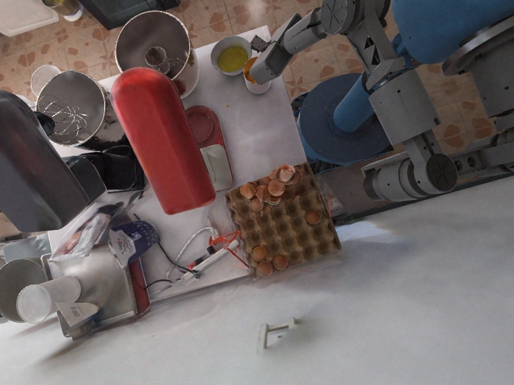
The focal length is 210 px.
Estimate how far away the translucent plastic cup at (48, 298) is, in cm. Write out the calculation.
True span: about 8.9 cm
Edge pixels: (40, 283), (56, 311)
Apparent span = sqrt((56 - 40)^2 + (311 - 283)^2) = 32 px
Distance from the camera = focal length * true span / apparent span = 210 * 8.9 / 32 = 58.4 cm
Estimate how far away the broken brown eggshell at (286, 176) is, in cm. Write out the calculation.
True span: about 5.7 cm
Edge pixels: (285, 184), (289, 165)
Apparent span = sqrt((289 - 285)^2 + (184 - 165)^2) = 19 px
Distance from the camera = focal length * true span / apparent span = 210 * 5.7 / 19 = 63.0 cm
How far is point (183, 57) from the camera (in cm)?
74.9
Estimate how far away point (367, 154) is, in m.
1.208
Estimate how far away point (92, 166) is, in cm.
56.4
